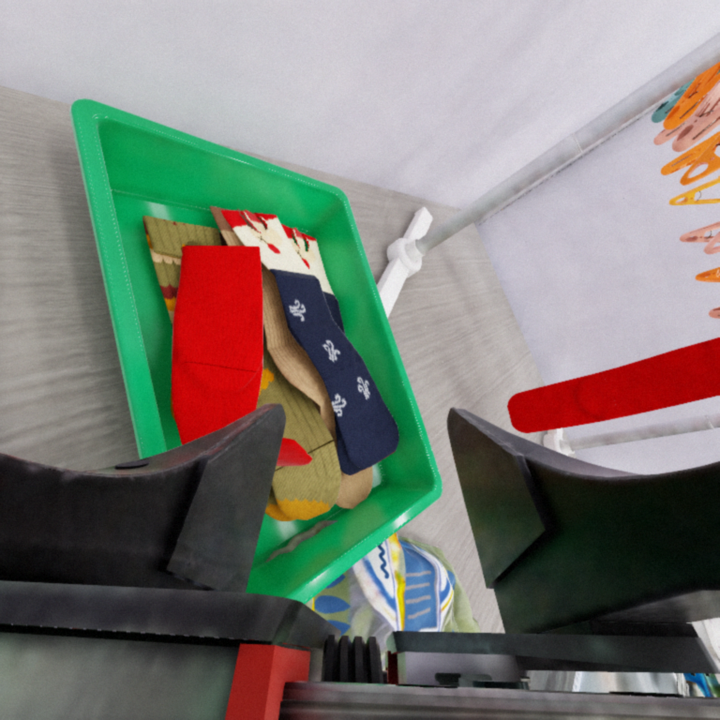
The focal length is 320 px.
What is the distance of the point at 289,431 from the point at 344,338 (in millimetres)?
117

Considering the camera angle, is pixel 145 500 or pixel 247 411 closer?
pixel 145 500

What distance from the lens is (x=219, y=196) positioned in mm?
309

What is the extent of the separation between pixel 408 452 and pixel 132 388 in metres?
0.256

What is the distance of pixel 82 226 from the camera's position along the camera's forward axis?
244 millimetres

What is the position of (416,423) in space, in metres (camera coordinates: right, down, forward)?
(0.059, 0.066, 0.331)

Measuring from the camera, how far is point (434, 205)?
70.3 centimetres

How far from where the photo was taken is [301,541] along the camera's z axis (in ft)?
0.881

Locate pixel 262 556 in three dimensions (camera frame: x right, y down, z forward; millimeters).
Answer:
(-78, 157, 253)

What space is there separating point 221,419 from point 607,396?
1.617ft

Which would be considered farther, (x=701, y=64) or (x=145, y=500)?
(x=701, y=64)

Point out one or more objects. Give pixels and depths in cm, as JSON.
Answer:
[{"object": "dark blue sock", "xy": [333, 352], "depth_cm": 31.1}, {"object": "green striped sock", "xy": [167, 258], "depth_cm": 26.3}]

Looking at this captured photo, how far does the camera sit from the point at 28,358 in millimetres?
202

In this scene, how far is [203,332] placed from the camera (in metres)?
0.240

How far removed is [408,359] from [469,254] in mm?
422

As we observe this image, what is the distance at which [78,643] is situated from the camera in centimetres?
2.5

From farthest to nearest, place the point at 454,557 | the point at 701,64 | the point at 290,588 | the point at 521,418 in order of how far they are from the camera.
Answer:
the point at 521,418 → the point at 454,557 → the point at 701,64 → the point at 290,588

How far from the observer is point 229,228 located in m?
0.297
